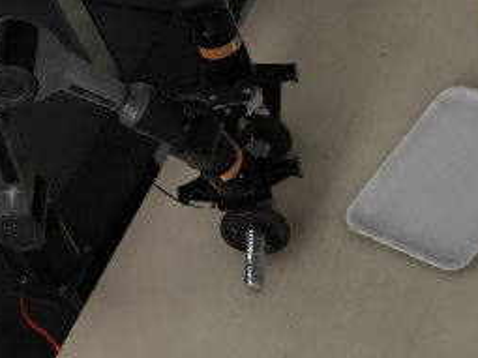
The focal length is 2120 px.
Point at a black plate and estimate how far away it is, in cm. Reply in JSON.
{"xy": [255, 216], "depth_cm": 272.6}
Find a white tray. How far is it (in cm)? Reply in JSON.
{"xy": [430, 180], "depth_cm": 275.8}
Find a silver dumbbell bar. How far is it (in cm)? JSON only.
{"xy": [257, 285], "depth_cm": 269.1}
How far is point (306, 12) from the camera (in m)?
3.056
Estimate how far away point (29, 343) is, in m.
3.520
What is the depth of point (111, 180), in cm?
293.9
